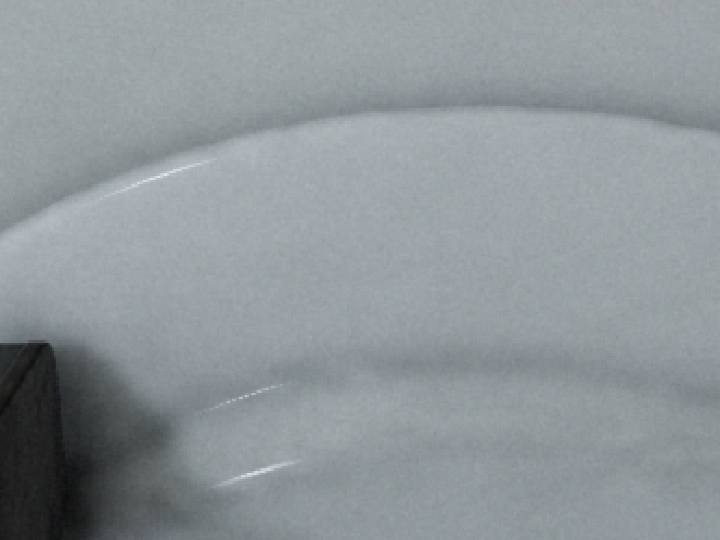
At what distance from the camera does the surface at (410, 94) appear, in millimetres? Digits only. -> 172
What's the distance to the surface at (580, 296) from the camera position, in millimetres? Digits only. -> 172
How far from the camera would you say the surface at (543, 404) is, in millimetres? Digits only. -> 171
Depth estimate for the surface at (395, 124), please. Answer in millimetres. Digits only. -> 171
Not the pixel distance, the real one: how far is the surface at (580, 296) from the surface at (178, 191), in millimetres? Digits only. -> 41
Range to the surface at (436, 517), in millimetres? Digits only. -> 173
